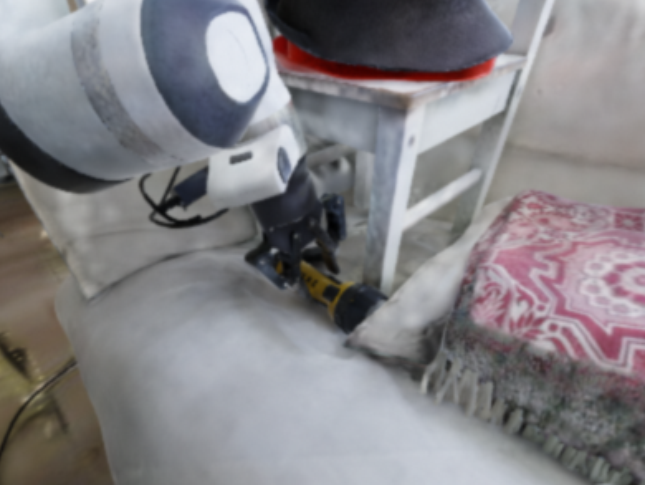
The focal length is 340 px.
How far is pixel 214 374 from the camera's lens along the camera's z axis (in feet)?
0.944

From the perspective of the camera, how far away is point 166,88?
0.614ft

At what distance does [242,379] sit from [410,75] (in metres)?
0.319

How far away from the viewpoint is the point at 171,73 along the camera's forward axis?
7.33 inches

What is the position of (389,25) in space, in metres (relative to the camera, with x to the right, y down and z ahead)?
(0.059, -0.188, 0.333)

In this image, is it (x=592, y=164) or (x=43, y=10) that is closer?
(x=43, y=10)

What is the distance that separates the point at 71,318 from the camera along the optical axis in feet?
1.495

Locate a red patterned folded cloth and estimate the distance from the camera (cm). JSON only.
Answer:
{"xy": [637, 331], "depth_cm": 21.7}

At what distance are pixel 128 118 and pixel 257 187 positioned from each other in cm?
9.8

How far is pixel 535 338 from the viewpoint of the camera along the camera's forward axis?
23.3 centimetres

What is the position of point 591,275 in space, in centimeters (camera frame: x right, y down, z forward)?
(22.9, 3.2, 28.5)

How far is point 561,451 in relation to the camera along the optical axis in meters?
0.211

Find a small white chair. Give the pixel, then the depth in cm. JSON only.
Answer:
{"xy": [363, 128], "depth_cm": 34.7}

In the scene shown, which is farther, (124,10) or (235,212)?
(235,212)

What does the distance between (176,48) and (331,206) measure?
248 mm

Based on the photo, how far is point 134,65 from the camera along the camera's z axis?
184 mm

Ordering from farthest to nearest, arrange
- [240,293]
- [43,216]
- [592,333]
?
[43,216]
[240,293]
[592,333]

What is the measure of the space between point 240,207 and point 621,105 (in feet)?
1.875

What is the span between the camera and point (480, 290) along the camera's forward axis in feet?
0.921
